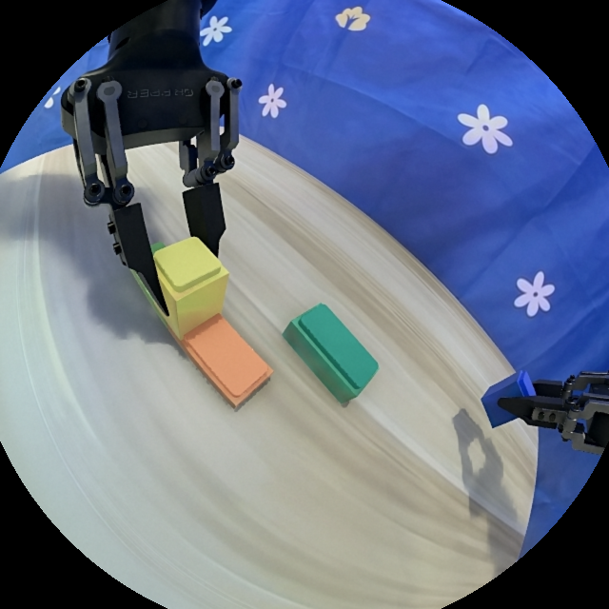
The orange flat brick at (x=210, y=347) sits 11.7 cm from the camera.
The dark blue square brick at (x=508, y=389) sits 12.4 cm from the camera.
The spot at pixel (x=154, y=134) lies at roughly 6.8 cm from the camera.
